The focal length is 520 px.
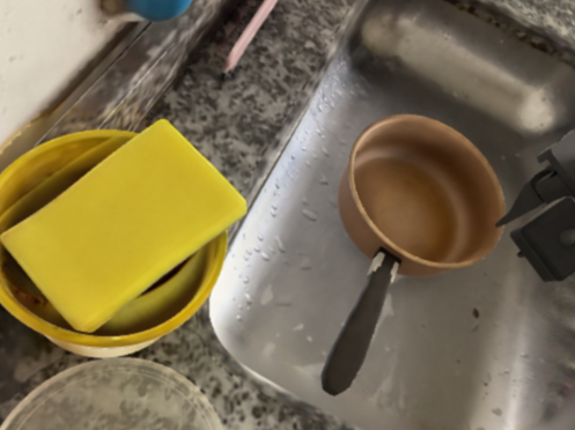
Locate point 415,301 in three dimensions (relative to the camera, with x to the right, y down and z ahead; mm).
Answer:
(138, 93, 557)

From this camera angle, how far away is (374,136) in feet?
1.924

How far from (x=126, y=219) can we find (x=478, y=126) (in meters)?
0.587

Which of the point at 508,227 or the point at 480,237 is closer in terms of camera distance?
the point at 480,237

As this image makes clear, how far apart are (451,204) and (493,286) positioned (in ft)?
0.353

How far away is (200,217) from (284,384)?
0.828 feet

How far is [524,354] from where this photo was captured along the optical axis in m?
0.536

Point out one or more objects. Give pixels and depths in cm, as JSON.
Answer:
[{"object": "small brown saucepan", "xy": [425, 210], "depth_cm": 61.7}, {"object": "yellow sponge", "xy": [98, 225], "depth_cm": 25.9}]

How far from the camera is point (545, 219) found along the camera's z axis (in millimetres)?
333

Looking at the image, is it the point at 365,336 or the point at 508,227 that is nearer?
the point at 365,336

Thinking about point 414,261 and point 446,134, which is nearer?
point 414,261

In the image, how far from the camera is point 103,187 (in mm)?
266

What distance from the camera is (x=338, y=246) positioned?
22.08 inches

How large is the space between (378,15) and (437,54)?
10.5 cm

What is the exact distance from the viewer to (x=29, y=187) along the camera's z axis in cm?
28.6

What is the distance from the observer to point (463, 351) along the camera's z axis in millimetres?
537

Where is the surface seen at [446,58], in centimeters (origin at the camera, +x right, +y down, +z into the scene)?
(22.0, -21.8, 72.9)

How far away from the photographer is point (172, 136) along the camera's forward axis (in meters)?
0.279
